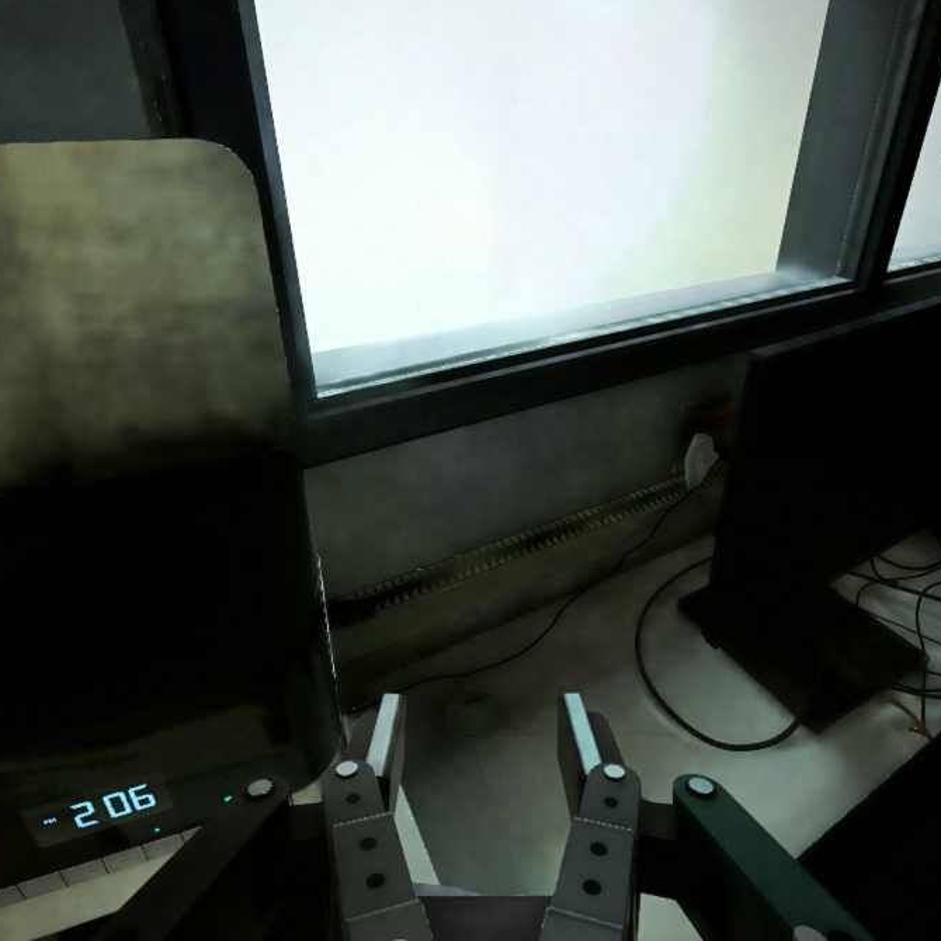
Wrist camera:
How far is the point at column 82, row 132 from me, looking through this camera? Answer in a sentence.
The camera depth at the point at column 82, row 132 is 388 millimetres.
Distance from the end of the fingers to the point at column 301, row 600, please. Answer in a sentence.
The straight-line distance between the gripper tips and the point at column 301, row 600 is 133 millimetres.
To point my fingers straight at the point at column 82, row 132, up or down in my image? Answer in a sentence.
Seen from the hand camera, aiming at the point at column 82, row 132 calls for a shift up.
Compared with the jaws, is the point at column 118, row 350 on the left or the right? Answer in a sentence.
The point at column 118, row 350 lies to the gripper's left.
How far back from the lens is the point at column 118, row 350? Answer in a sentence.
The point at column 118, row 350 sits 354 millimetres from the camera.
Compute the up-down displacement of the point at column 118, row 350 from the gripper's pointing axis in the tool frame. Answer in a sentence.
In gripper coordinates, the vertical delta from the gripper's pointing axis to the point at column 118, row 350 is 126 millimetres up.
